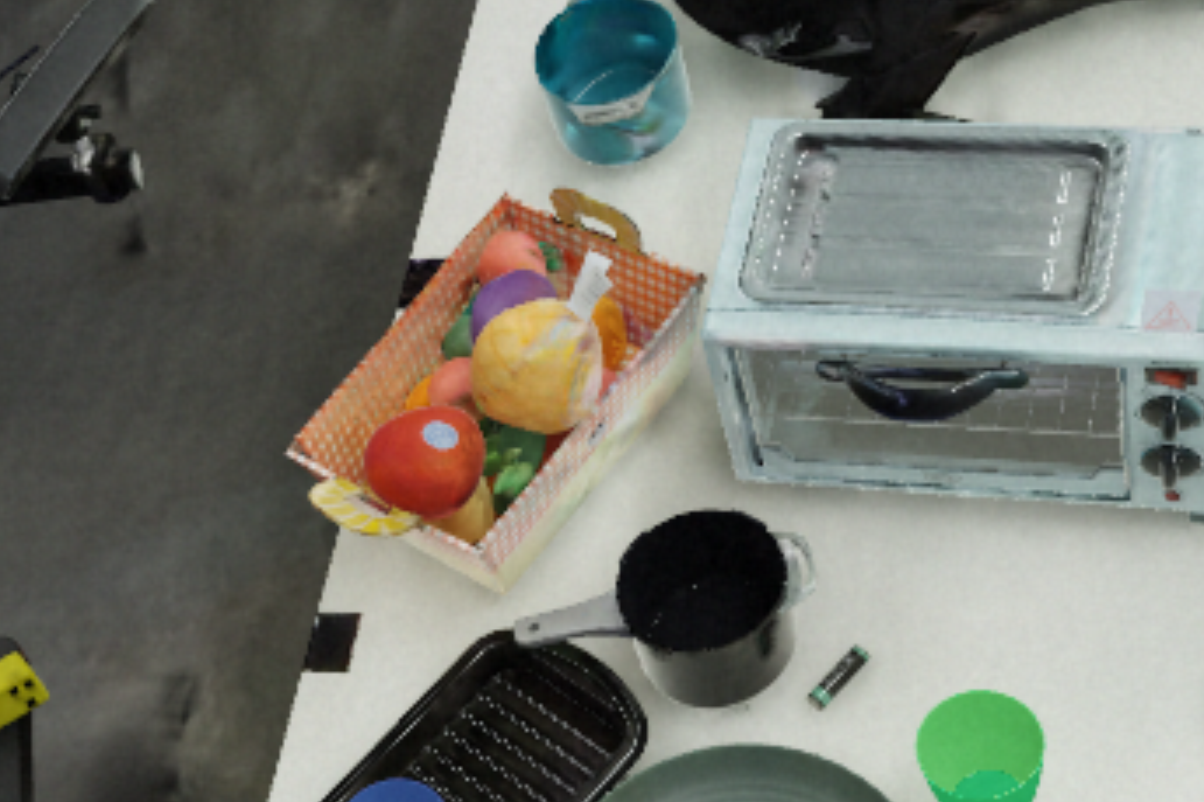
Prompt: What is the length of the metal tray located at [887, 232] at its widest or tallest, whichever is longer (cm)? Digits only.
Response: 23

